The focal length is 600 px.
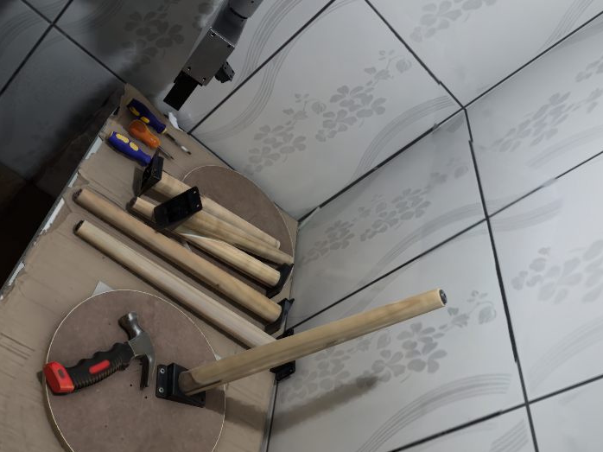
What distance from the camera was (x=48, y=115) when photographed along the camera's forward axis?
1236mm

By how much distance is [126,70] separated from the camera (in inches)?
45.22

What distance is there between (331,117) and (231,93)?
0.202 meters

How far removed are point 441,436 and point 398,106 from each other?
640 millimetres

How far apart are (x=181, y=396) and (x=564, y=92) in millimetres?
753

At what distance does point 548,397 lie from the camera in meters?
0.654

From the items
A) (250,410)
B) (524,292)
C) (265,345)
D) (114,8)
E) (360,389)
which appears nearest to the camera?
(524,292)

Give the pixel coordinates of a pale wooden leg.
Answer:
[191,294]

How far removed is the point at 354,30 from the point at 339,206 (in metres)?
0.379

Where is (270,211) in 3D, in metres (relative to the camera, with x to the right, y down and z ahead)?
(-0.065, -0.031, 1.259)

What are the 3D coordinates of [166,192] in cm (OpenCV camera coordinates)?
(-23.3, -5.8, 102.4)

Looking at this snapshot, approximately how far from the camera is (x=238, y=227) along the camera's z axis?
1122mm

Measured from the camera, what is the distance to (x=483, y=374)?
73.8 cm

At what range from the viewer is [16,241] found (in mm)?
1442

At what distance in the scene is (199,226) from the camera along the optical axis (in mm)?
1002

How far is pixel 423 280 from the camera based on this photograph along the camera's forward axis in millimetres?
928

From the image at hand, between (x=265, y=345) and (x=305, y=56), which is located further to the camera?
(x=305, y=56)

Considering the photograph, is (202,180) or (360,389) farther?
(202,180)
